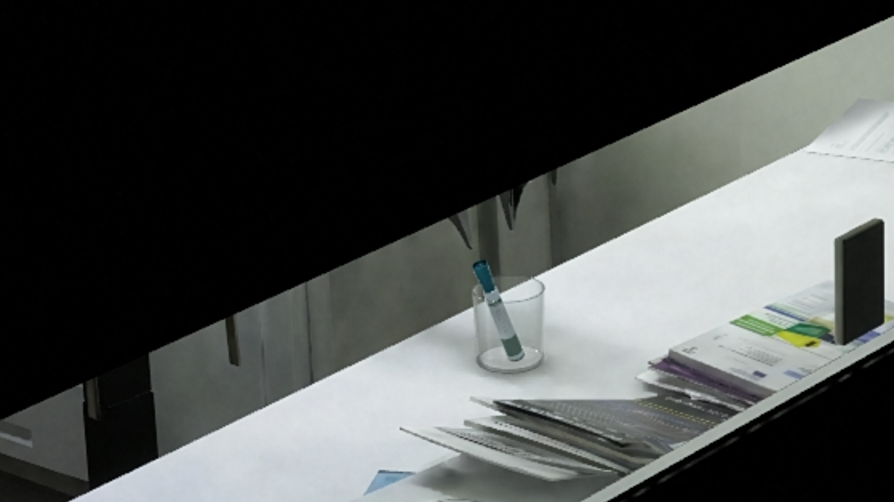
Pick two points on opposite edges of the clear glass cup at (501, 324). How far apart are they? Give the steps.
Real size ~ 7.8 cm
Opposite edges: (475, 324), (545, 324)
Size in pixels = 545 - 475 = 70 px
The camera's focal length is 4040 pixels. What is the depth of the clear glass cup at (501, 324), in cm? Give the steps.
Depth = focal length * real size / size in pixels = 4040 * 7.8 / 70 = 450.2 cm
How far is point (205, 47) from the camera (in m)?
3.350
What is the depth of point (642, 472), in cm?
402.4
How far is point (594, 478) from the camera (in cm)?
411.7
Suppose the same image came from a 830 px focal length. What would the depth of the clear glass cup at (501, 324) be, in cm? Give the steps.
Depth = focal length * real size / size in pixels = 830 * 7.8 / 70 = 92.5 cm
